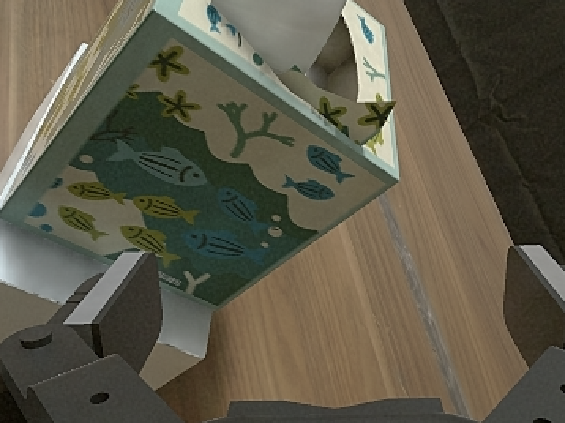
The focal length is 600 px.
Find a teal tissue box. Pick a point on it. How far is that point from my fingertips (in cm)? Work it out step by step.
Where the fingertips would meet: pixel (332, 274), depth ≈ 15.4 cm
Teal tissue box: pixel (218, 152), depth ≈ 23.1 cm
Ahead = object depth - fingertip depth = 23.1 - 15.4 = 7.7 cm
Right of the fingertips ≈ -4.4 cm
Down from the fingertips ≈ -3.5 cm
Total distance = √(ahead² + right² + down²) = √(7.7² + (-4.4)² + (-3.5)²) = 9.5 cm
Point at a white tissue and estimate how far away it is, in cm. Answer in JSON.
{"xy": [294, 3], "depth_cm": 19.6}
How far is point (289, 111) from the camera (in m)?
0.21
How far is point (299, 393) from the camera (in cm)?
41.7
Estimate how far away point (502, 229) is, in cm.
80.2
